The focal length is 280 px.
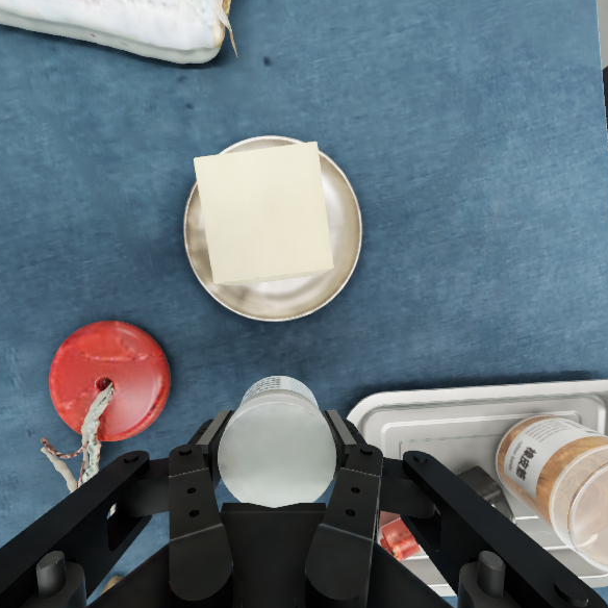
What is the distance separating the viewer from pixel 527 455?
8.97 inches

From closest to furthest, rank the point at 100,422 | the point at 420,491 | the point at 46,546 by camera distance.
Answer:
the point at 46,546 → the point at 420,491 → the point at 100,422

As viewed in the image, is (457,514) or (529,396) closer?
(457,514)

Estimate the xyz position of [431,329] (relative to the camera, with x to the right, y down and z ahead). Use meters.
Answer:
(0.106, 0.024, 0.250)

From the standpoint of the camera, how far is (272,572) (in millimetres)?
59

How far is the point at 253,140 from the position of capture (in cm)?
21.7

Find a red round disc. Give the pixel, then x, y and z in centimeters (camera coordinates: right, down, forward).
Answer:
[103,364], at (-16.0, 4.9, 21.0)

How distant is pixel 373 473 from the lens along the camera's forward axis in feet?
0.312

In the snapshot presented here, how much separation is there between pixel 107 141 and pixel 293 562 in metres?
0.289

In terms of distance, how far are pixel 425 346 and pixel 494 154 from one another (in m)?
0.162

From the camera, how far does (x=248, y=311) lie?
0.225 m

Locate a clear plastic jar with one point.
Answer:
(542, 456)

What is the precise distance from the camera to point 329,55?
235 mm

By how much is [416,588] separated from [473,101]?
0.307m

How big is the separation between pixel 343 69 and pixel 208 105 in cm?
10.7

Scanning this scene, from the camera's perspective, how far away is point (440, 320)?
250 millimetres

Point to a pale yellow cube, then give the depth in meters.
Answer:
(287, 231), 0.165 meters

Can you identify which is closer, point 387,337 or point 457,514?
point 457,514

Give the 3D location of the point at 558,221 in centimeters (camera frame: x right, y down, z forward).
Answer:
(20.7, -6.5, 25.6)

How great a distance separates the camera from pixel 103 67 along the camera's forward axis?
0.219 metres
